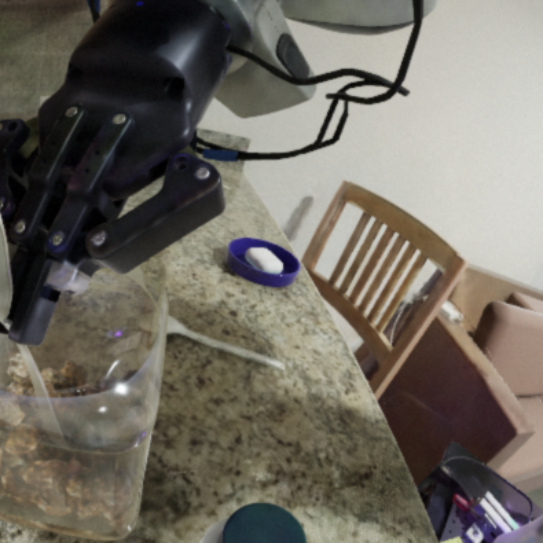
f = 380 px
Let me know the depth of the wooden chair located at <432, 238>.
about 91.7 cm

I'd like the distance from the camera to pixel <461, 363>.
about 120.3 cm

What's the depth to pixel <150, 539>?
about 19.9 cm

